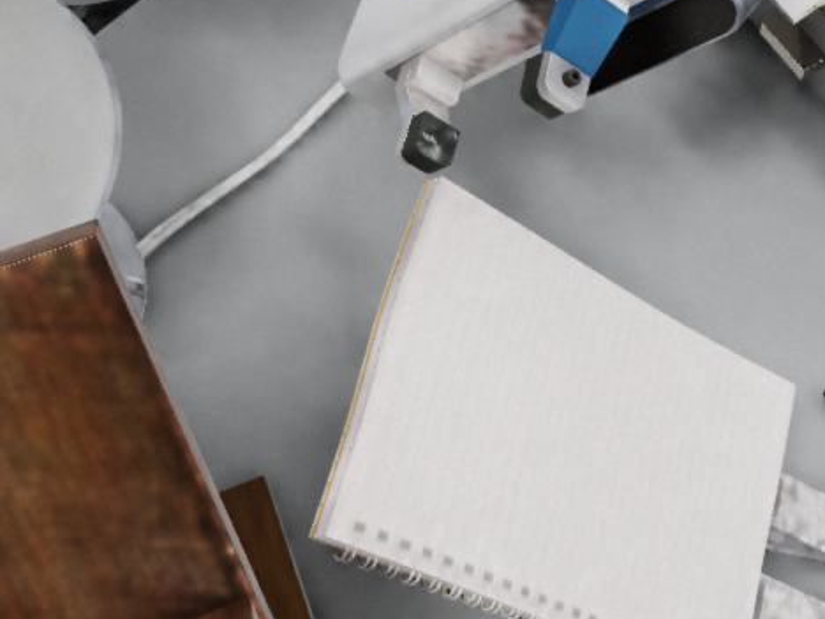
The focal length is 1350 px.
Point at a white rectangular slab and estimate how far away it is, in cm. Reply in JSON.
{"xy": [512, 392], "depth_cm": 47.6}
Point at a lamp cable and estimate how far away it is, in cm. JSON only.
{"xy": [159, 233], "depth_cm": 65.6}
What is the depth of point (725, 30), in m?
0.474
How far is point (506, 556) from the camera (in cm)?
46.2
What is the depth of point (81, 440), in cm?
35.1
